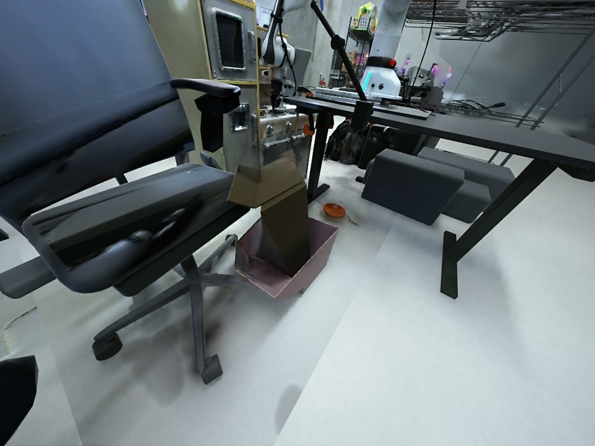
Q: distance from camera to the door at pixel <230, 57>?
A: 78.6 centimetres
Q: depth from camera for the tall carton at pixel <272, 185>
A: 55.1 centimetres
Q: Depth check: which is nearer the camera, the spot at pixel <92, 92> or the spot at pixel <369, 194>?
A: the spot at pixel <92, 92>
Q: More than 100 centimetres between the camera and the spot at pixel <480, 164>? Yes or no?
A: yes
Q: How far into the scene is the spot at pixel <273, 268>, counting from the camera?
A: 86.8 centimetres
